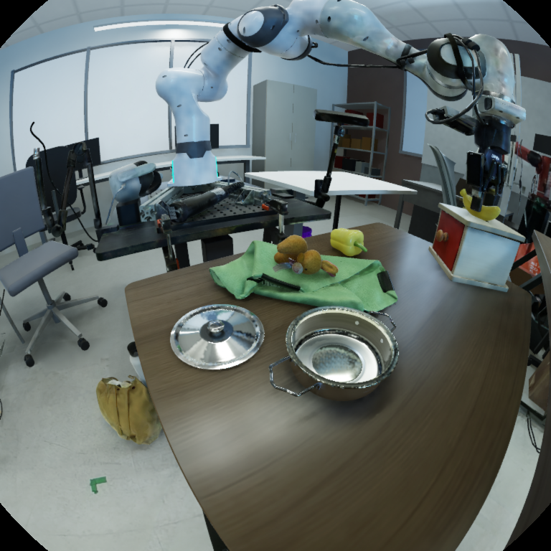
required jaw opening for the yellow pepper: 5.9 cm
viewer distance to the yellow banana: 31.9 cm
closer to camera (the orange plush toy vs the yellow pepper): the orange plush toy
